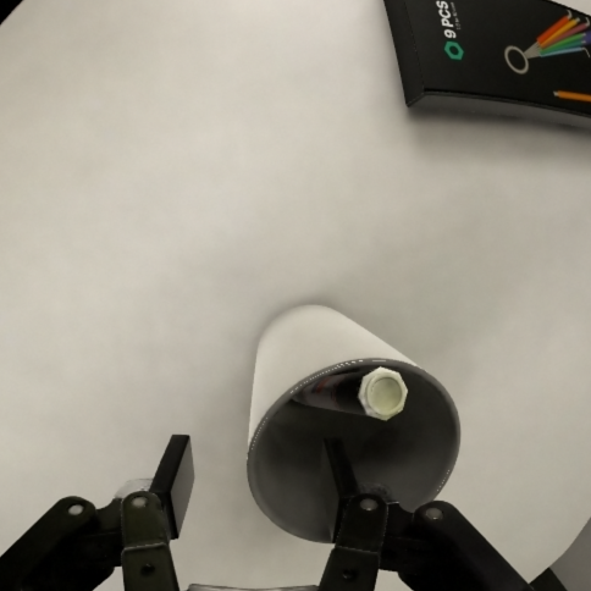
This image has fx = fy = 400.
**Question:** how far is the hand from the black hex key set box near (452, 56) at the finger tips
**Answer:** 25 cm in a straight line.

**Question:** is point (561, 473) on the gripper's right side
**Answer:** Yes.

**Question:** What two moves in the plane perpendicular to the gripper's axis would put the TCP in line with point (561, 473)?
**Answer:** Shift 31 cm to the right and 14 cm down.

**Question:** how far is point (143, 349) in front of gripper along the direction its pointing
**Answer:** Around 11 cm to go.

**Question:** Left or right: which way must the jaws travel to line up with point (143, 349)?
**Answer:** Going by the photo, left.

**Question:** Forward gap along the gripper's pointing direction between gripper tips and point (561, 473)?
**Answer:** 13 cm.

